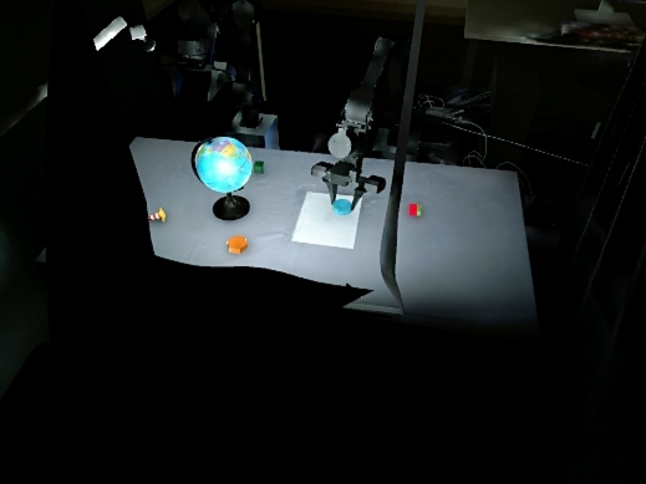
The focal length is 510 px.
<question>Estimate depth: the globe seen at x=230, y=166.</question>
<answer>The globe seen at x=230, y=166 sits about 1.23 meters away.</answer>
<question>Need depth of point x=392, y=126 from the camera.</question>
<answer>Close to 1.59 meters.</answer>
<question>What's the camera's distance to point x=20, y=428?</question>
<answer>It's 0.48 meters away.</answer>
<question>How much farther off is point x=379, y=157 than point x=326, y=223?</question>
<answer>Around 0.27 meters deeper.</answer>
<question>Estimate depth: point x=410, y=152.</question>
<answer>1.60 meters or so.</answer>
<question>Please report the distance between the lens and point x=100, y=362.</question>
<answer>It's about 0.54 meters away.</answer>
